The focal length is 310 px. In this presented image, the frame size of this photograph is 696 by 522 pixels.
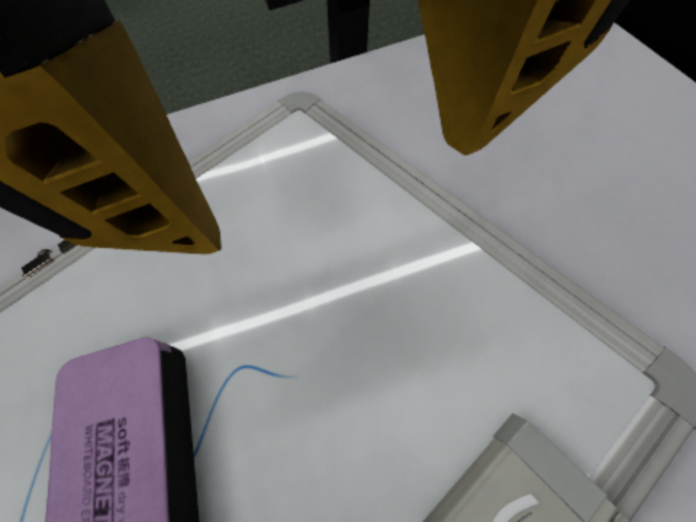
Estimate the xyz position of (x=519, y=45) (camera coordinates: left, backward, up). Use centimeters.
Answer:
(-3.6, -6.9, 4.6)

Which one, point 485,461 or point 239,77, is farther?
point 239,77

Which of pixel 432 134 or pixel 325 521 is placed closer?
pixel 325 521

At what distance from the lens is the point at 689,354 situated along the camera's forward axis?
0.176m

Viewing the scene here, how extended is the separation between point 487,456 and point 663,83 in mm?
301

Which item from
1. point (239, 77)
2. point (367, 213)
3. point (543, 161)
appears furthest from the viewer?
point (239, 77)

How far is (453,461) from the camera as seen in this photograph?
0.472ft

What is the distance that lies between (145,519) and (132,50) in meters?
0.159

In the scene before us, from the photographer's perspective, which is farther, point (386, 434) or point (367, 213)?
point (367, 213)

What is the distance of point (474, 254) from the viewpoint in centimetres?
18.6

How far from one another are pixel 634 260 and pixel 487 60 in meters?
0.183

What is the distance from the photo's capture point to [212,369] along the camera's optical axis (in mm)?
157

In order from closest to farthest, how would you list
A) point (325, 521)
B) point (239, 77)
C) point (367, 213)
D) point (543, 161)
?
point (325, 521) → point (367, 213) → point (543, 161) → point (239, 77)

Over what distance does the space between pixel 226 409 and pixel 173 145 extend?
12.8 centimetres

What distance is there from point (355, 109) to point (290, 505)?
26.1cm

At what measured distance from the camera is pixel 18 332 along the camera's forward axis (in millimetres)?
163

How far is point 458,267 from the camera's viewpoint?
183 mm

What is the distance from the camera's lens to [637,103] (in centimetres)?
24.9

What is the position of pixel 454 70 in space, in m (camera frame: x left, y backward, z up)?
(-0.029, -0.091, 0.054)

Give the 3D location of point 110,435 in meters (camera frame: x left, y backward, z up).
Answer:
(0.101, -0.119, -0.074)

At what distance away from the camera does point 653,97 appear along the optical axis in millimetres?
251

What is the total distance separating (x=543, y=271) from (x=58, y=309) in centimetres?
28.3

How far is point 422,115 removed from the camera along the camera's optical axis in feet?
0.810
